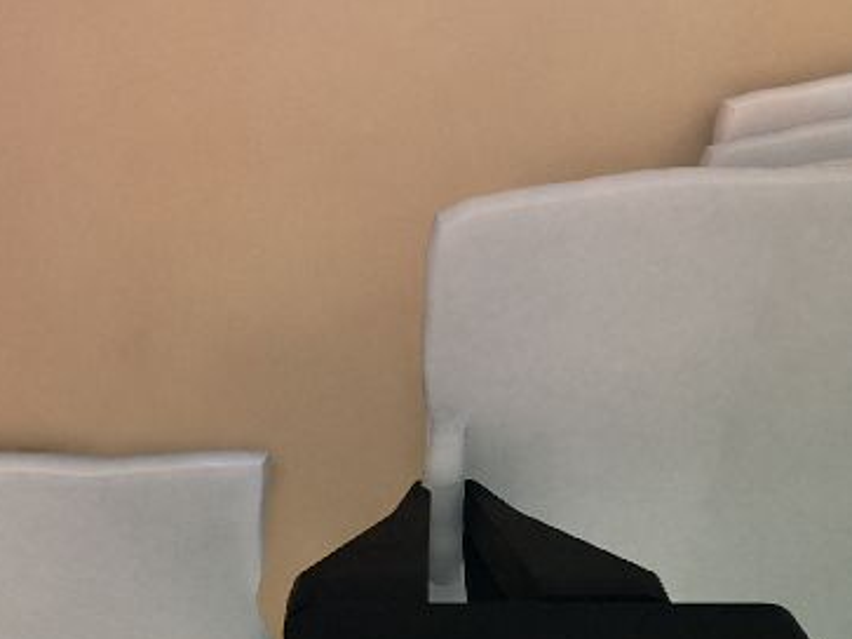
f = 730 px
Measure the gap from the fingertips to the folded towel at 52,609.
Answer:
About 204mm from the folded towel at 52,609.
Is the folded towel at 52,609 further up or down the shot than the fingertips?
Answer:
In the shot, the folded towel at 52,609 appears further down.
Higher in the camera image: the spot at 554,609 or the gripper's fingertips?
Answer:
The gripper's fingertips are higher in the camera image.
